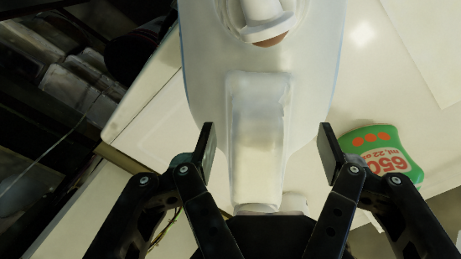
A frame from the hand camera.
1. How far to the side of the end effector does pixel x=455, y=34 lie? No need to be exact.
right 30cm
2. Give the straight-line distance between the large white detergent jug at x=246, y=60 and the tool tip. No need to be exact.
5cm
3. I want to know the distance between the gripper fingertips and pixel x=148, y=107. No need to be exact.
36cm
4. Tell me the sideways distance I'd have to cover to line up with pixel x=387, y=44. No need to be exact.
right 20cm
